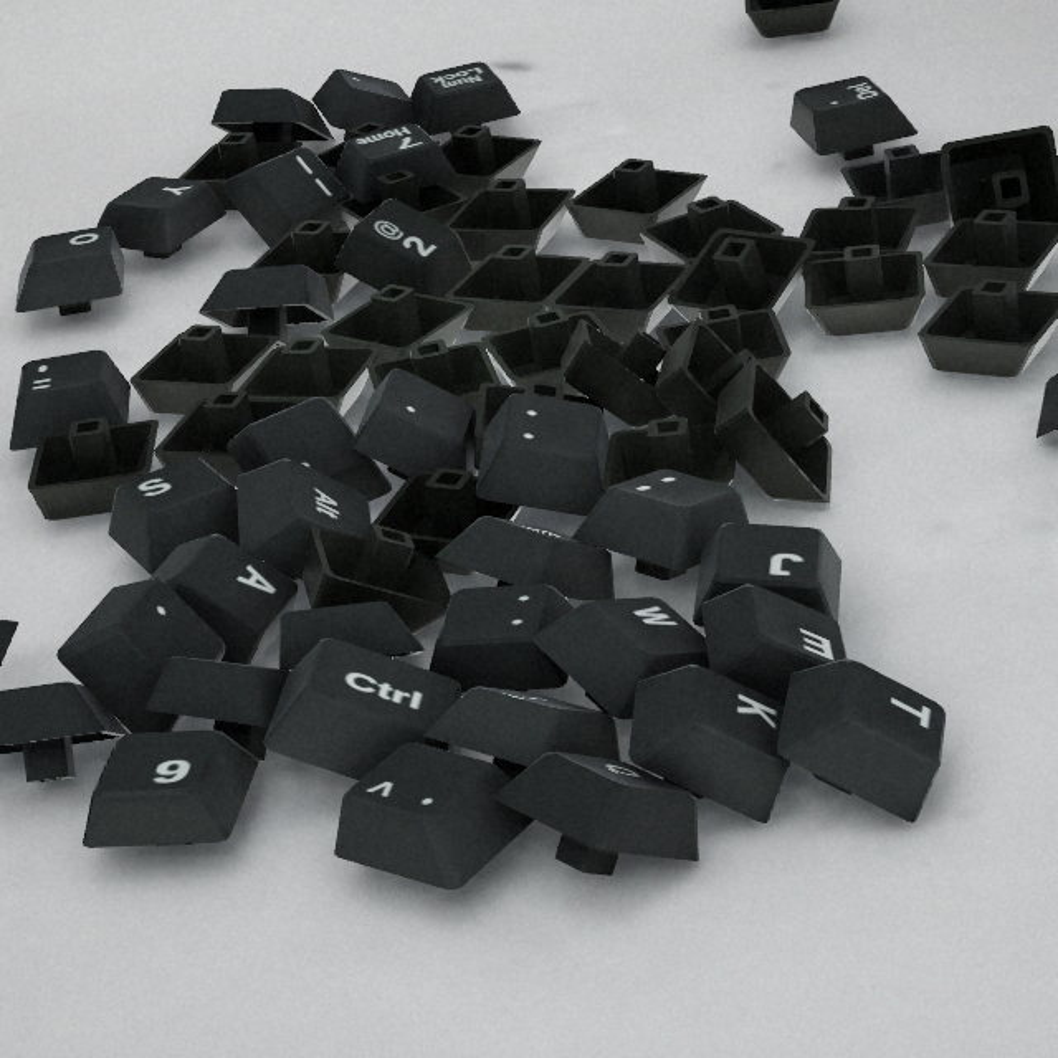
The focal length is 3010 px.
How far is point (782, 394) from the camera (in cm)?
43.0
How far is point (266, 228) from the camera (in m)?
0.529
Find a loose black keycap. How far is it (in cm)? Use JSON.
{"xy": [590, 797], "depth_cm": 34.0}
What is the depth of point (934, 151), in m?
0.509
